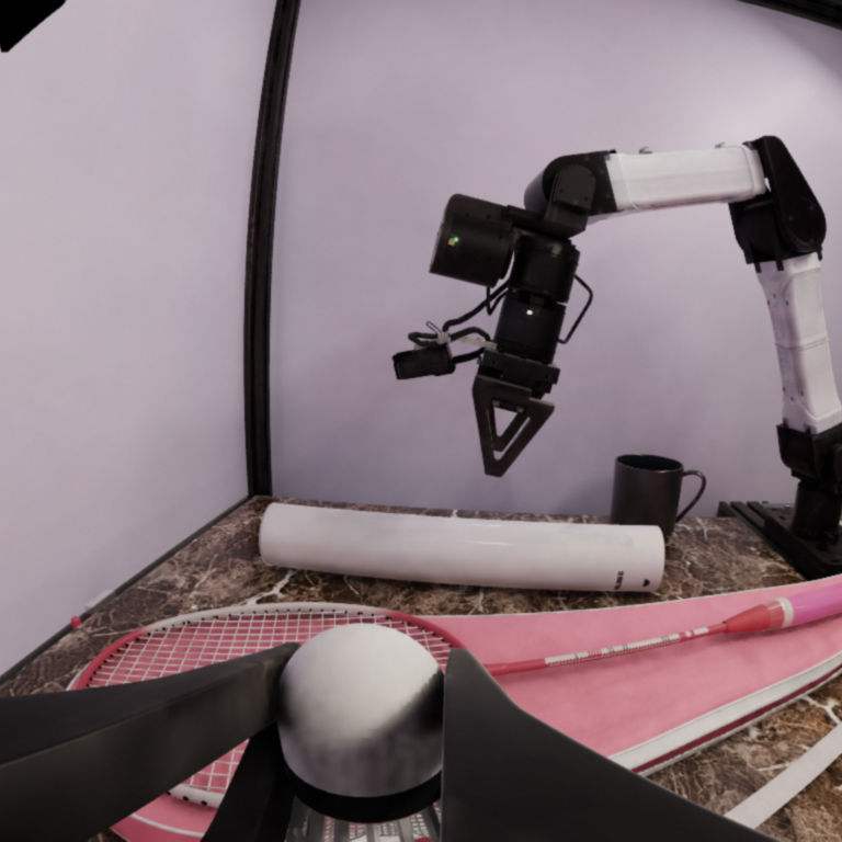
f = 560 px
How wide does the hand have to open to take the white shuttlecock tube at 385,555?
63 mm
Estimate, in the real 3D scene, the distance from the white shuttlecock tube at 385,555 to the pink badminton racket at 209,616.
183 mm
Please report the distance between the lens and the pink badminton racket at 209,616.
362 mm
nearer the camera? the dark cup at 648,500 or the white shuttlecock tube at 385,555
the white shuttlecock tube
